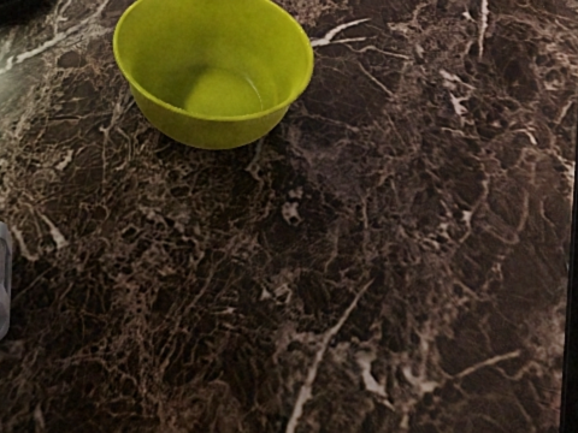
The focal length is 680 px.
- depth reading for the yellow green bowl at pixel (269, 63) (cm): 44
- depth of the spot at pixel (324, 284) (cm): 37
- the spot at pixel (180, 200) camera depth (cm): 39
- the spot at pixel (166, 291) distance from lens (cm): 35
